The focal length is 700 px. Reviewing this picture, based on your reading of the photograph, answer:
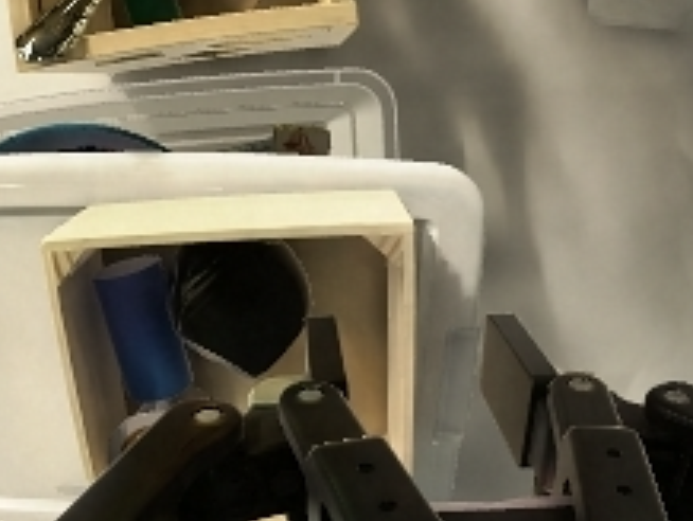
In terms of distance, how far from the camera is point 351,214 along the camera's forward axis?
24.8cm

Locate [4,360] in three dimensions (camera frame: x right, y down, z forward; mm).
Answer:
(-165, 46, 306)

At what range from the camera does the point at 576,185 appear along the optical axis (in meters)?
0.430

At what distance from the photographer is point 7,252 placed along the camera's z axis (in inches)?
11.58

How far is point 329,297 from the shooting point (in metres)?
0.301

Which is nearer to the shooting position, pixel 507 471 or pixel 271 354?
pixel 271 354

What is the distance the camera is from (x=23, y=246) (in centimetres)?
29.4

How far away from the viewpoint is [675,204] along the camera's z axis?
1.436 ft

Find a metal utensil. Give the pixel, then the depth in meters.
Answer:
(46, 46), 0.244 meters

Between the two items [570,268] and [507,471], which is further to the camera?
[507,471]

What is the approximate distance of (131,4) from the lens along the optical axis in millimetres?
354

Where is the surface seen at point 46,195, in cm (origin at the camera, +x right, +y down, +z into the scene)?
(-13.1, -3.1, 28.6)

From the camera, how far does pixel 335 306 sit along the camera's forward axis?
0.302 metres

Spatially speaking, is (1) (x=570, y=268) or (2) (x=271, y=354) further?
(1) (x=570, y=268)

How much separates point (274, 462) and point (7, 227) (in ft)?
0.761

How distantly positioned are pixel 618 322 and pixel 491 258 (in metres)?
0.105

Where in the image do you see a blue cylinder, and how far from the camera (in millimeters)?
(138, 306), 268 millimeters

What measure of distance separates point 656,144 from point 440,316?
0.227 m

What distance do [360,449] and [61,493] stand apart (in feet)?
0.943
